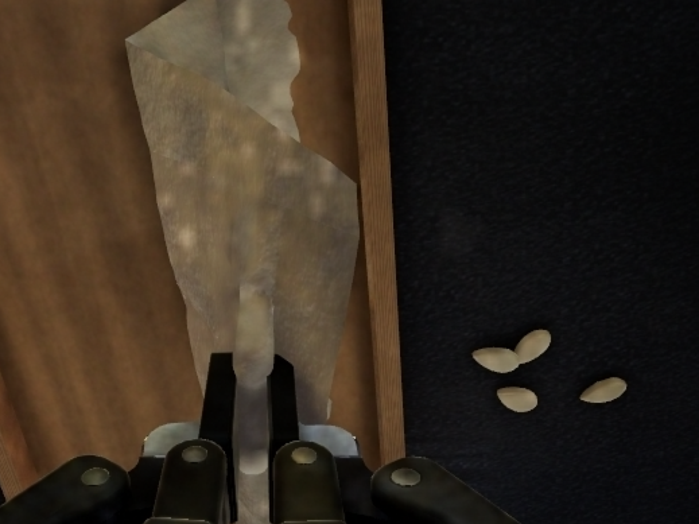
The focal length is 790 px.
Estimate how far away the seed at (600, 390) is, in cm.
30.3
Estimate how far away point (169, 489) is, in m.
0.141
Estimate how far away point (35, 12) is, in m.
0.241
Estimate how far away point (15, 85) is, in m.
0.252
